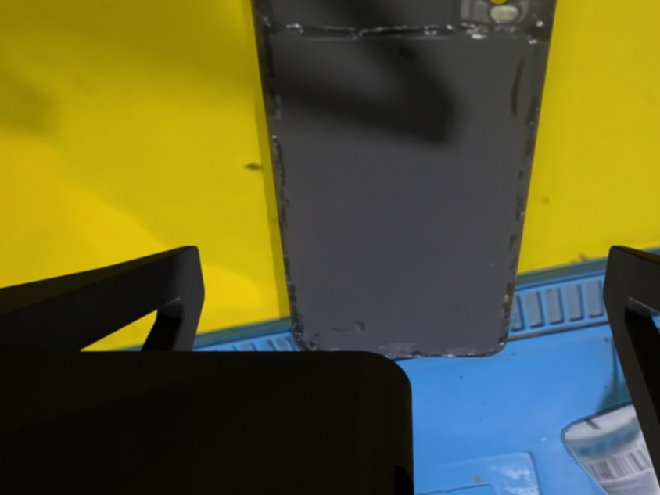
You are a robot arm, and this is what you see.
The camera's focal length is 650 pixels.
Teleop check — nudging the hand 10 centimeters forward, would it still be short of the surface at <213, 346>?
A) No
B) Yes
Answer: A
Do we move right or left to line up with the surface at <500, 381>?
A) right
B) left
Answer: A
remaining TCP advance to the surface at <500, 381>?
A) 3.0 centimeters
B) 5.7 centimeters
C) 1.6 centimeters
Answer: B
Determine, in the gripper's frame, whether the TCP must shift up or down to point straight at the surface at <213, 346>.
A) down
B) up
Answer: A
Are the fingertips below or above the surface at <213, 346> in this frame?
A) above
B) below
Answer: A
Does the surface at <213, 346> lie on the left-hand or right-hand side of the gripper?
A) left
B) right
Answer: A
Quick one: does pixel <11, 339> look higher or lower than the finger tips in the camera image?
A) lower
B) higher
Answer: A
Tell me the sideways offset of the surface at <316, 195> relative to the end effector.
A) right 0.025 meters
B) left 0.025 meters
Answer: B
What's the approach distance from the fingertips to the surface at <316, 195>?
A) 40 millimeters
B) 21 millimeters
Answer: A
